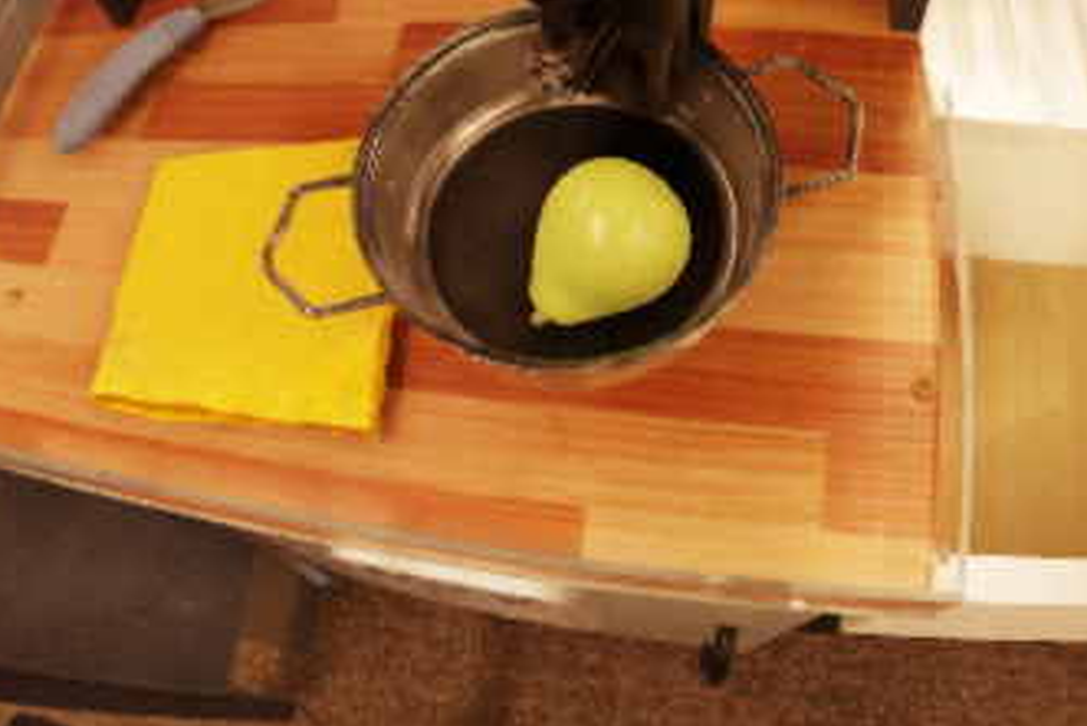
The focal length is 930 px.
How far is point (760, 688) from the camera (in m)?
0.67
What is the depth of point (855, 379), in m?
0.26
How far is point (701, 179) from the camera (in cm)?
22.9
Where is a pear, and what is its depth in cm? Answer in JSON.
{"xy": [596, 274], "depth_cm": 19.6}
